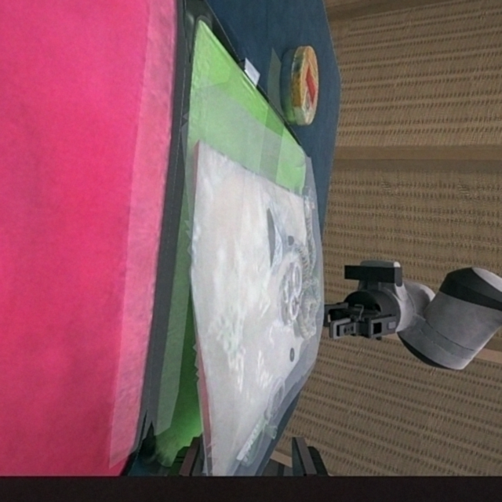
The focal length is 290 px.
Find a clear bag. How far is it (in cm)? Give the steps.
Location: (247, 380)
Endpoints: (241, 61), (266, 451)
Size in pixels = √((266 − 241)² + (451 − 61)²) = 391 px
Actual size ≈ 26.5 cm
Distance from the camera = focal length × actual size / size in pixels = 290 × 26.5 / 391 = 19.7 cm
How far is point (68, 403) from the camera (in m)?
0.125
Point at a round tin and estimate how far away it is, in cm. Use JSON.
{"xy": [289, 57], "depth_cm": 29.9}
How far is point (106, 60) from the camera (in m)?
0.116
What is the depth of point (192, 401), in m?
0.214
